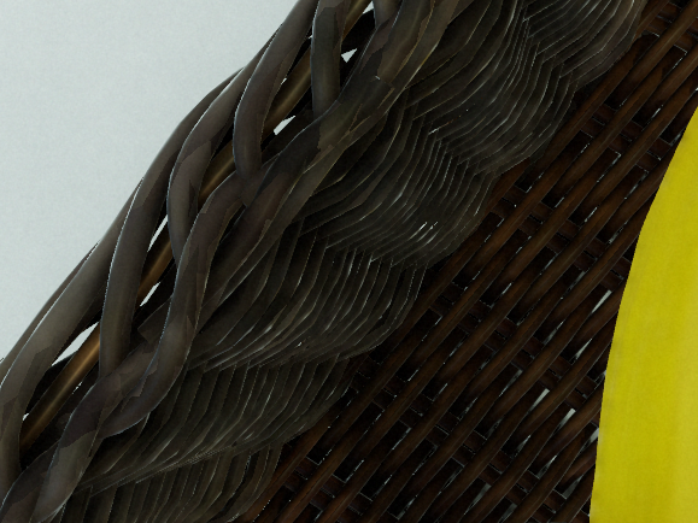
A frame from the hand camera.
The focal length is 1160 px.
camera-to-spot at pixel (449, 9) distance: 4.9 inches
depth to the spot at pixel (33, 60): 9.0 inches
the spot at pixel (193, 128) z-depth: 4.9 inches
